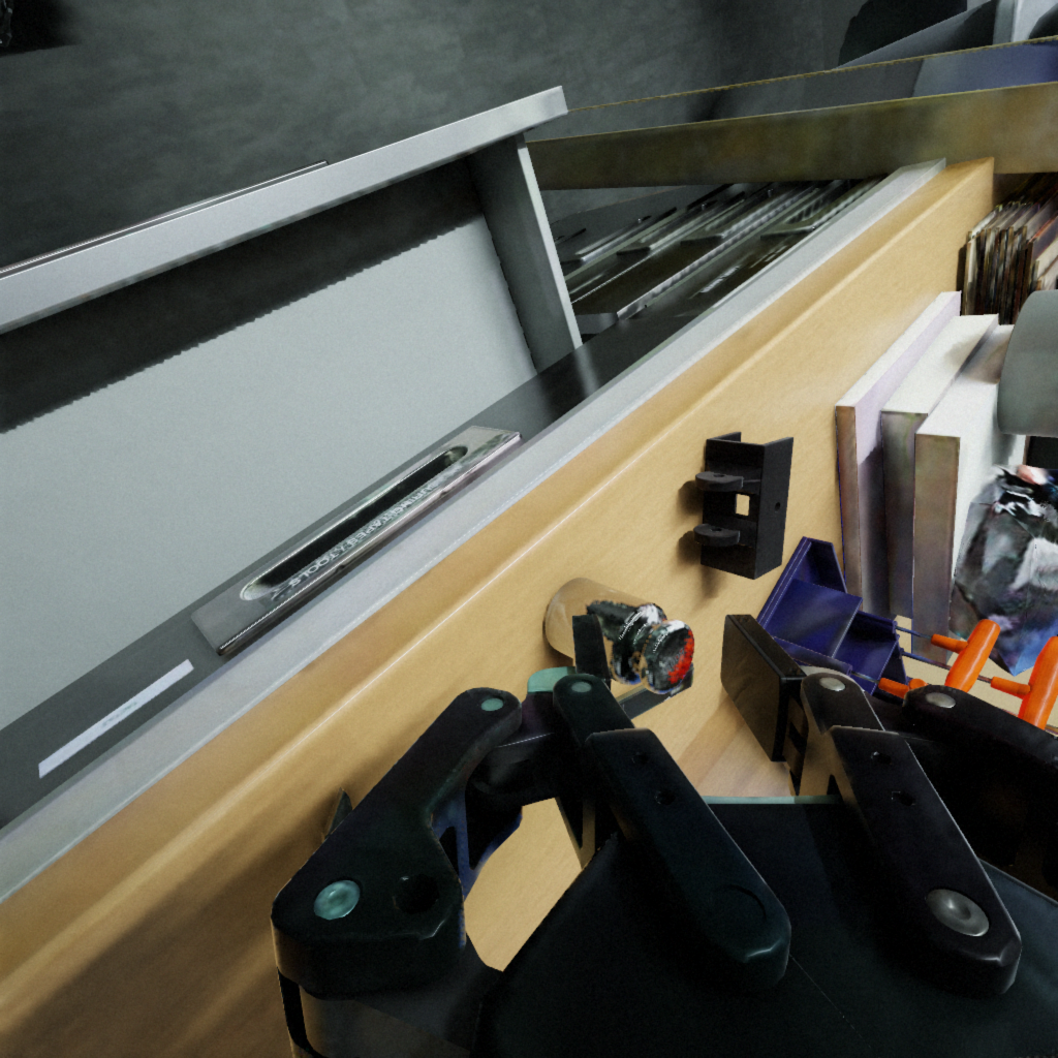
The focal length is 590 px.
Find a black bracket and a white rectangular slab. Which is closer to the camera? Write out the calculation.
Black bracket: at (734, 532), depth ~ 31.9 cm
White rectangular slab: at (952, 475), depth ~ 41.2 cm
Depths: 31.9 < 41.2
Closer to the camera: black bracket
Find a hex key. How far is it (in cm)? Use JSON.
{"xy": [968, 659], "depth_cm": 37.0}
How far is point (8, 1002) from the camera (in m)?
0.17
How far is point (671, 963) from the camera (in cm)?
6.7
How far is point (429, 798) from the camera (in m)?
0.09
